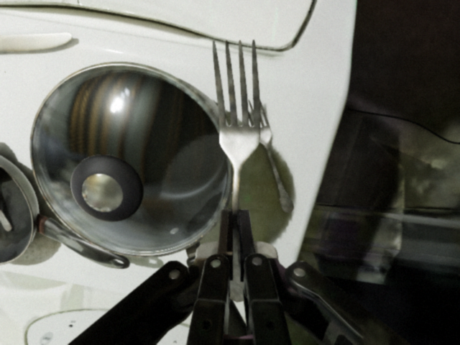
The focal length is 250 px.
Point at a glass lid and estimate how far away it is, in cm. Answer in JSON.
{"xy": [93, 139], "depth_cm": 20.4}
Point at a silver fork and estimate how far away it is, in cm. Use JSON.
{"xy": [234, 142], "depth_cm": 14.4}
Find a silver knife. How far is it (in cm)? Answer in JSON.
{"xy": [39, 42], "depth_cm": 31.8}
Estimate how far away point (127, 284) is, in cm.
44.3
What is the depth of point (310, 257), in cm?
119.9
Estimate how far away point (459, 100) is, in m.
1.138
